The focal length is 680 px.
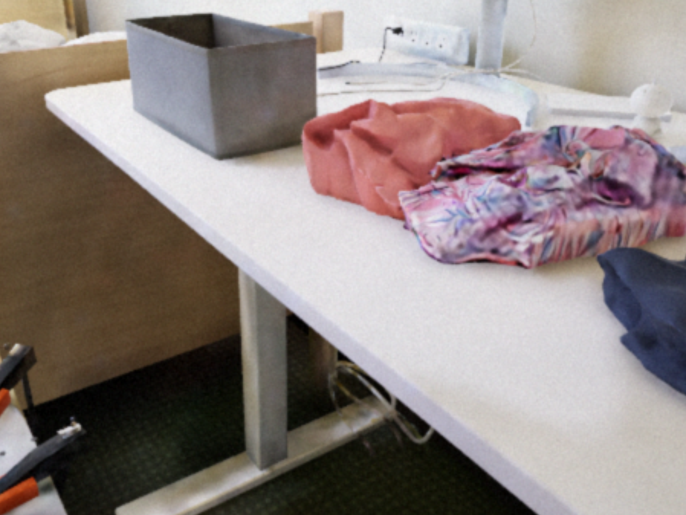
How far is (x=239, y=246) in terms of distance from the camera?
1.926 ft

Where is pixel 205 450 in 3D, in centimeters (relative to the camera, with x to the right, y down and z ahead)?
(-33.7, 46.3, 167.0)

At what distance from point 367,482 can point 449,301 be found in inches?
46.83

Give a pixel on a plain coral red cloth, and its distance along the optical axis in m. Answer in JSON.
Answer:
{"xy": [370, 176], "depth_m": 0.627}

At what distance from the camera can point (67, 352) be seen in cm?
138.9

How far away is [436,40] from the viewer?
4.193 ft

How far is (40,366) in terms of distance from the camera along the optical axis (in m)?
1.363

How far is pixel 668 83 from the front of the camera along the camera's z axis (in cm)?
102.2

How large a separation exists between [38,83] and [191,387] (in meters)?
0.996

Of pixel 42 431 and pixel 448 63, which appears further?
pixel 42 431

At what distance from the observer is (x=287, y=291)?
53.0cm

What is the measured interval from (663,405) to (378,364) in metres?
0.167

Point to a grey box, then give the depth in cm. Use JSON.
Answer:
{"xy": [191, 71], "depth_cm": 76.8}

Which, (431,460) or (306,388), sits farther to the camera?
(306,388)

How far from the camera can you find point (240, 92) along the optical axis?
76.2cm

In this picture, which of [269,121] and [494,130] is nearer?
[494,130]

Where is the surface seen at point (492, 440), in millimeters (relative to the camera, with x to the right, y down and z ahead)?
(80, 98, 387)

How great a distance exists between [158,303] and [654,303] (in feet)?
3.931

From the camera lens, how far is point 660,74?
40.41 inches
